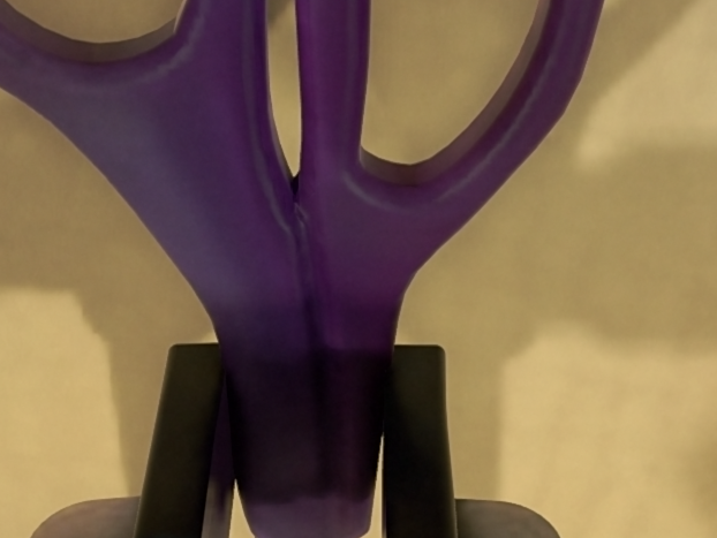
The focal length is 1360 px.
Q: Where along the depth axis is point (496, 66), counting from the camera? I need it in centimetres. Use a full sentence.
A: From the viewpoint of this photo, point (496, 66) is 19.1 centimetres away.
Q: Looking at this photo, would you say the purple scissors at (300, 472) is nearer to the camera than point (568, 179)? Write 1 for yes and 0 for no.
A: 1
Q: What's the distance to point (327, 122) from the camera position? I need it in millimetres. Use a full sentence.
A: The estimated depth of point (327, 122) from the camera is 143 millimetres.
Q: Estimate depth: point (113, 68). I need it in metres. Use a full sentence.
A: The z-distance from the camera to point (113, 68) is 0.140 metres.
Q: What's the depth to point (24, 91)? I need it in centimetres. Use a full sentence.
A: Point (24, 91) is at a depth of 14.0 centimetres.
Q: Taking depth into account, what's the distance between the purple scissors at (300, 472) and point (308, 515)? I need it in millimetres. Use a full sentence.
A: Measured point to point, the purple scissors at (300, 472) and point (308, 515) are 8 millimetres apart.
